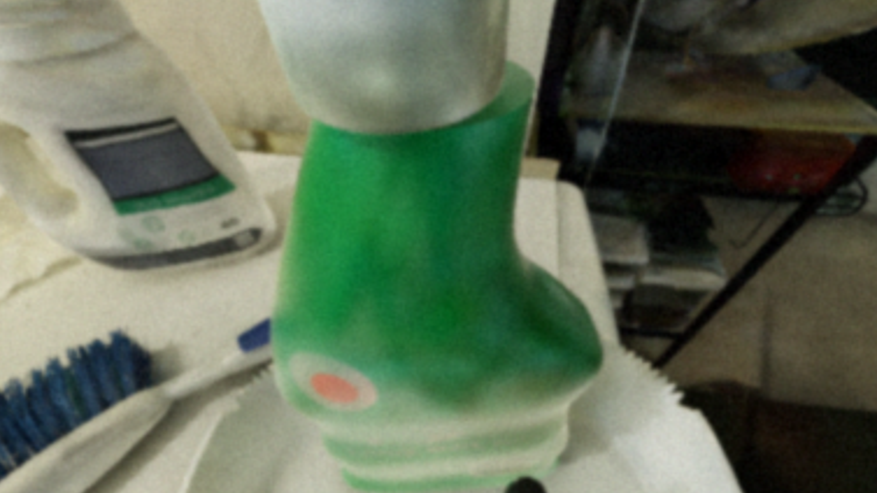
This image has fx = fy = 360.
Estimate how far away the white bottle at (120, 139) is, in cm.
24.8
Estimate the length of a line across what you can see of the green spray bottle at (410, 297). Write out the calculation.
Actual span ≈ 7.3 cm
Edges: (269, 334), (539, 265)
Span in the image = sqrt((539 - 269)^2 + (334 - 265)^2) = 279 px
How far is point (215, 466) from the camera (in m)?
0.17
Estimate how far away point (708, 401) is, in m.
1.27
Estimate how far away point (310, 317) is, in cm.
7.6
